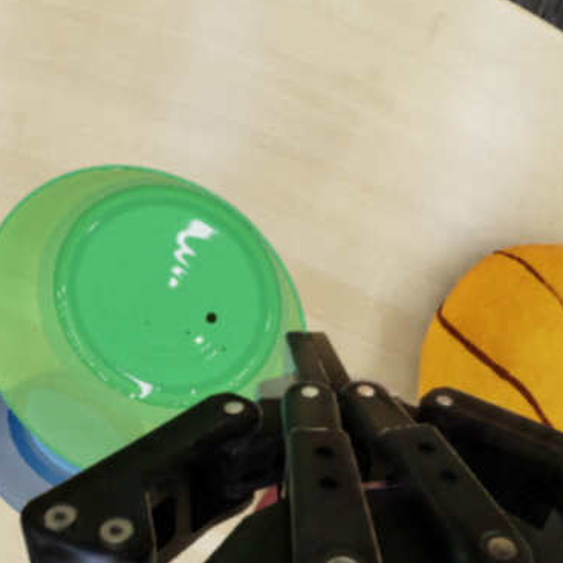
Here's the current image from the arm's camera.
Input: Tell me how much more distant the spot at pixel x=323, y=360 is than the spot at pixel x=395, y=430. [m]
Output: 0.045 meters.
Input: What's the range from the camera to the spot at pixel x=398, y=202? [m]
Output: 0.282 meters.
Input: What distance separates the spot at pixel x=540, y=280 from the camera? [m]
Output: 0.223 meters.
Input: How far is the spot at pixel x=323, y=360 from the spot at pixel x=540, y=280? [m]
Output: 0.134 meters.
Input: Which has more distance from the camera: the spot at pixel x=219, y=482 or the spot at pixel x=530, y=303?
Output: The spot at pixel x=530, y=303.
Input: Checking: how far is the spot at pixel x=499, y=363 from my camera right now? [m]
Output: 0.213 meters.
